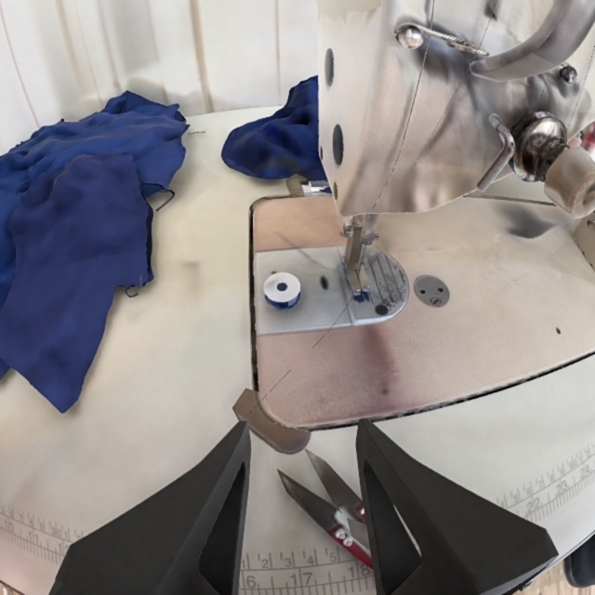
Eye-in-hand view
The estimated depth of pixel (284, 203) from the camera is 23.1 centimetres.
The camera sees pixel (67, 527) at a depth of 9.1 centimetres.
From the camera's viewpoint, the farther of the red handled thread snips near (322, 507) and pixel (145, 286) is pixel (145, 286).
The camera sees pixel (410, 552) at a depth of 6.4 centimetres.
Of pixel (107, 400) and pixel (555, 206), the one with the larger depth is pixel (555, 206).
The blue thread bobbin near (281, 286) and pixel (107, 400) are 12.1 centimetres apart.
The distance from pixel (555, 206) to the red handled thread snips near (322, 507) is 38.9 centimetres.
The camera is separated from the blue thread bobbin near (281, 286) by 17.5 centimetres.
